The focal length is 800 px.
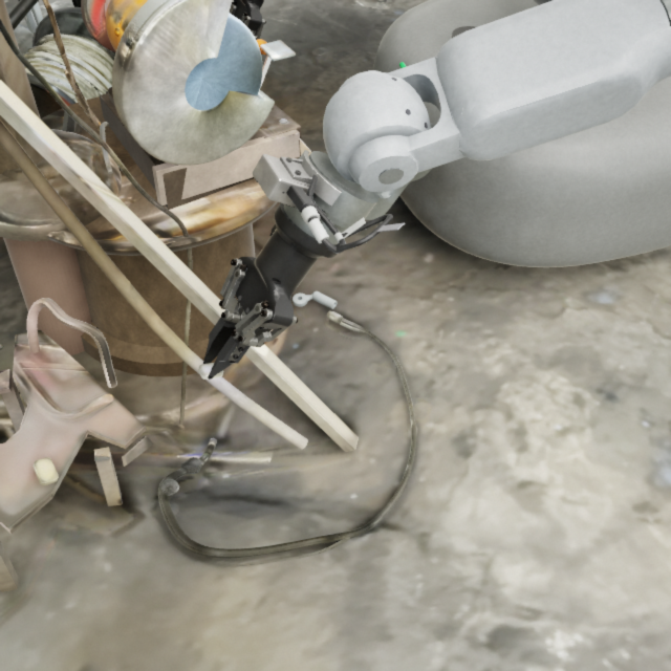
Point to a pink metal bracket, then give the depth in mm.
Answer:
[42, 383], 891 mm

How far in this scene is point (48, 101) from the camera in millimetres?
1207

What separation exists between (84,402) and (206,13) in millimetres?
440

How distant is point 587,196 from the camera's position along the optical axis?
3.559 feet

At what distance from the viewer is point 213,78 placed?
91.7cm

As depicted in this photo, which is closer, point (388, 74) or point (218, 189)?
point (388, 74)

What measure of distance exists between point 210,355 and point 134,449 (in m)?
0.144

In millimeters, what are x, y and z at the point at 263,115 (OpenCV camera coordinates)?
(-87, -266, 972)

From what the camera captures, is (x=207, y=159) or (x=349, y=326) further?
(x=349, y=326)

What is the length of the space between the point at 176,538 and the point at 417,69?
1.816ft

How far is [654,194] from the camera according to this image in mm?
1111

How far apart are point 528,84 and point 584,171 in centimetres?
45.5

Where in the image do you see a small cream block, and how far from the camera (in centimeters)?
(45, 468), 80.3 centimeters

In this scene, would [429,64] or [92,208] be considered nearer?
[429,64]

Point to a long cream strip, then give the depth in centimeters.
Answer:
[210,309], 92.1 centimeters

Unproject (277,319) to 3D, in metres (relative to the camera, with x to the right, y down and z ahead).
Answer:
(-0.055, -0.015, 0.758)

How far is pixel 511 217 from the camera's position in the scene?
43.88 inches

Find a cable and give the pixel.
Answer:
(176, 532)

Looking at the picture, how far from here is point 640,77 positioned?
0.642 meters

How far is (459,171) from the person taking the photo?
3.657 feet

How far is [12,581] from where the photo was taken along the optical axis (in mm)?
803
